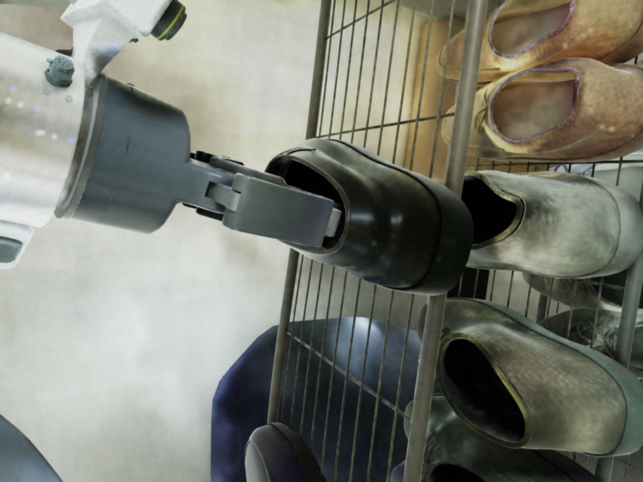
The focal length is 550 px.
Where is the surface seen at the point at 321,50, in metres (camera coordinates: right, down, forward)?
(0.000, -0.221, 0.633)

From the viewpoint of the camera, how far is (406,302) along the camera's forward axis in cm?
101.8

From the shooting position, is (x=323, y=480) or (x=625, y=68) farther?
(x=323, y=480)

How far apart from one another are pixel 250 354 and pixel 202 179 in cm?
54.0

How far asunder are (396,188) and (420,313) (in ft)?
1.201

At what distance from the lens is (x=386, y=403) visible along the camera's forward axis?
44.3 cm

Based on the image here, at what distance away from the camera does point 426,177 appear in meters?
0.381

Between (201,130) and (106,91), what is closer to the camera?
(106,91)

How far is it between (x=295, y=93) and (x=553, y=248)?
558mm

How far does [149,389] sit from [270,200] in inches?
25.58

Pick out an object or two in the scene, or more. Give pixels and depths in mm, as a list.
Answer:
- dark shoe (404, 249): 319 mm
- shoe rack (462, 132): 379 mm

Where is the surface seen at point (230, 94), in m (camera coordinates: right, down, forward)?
(-0.140, -0.227, 0.846)

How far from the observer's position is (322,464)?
1.747 ft

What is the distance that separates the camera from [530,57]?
0.513m

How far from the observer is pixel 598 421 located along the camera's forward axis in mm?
429

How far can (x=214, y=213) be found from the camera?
0.315 meters

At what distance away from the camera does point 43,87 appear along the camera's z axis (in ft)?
0.791

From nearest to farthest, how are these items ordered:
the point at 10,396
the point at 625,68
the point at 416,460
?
the point at 416,460 < the point at 625,68 < the point at 10,396
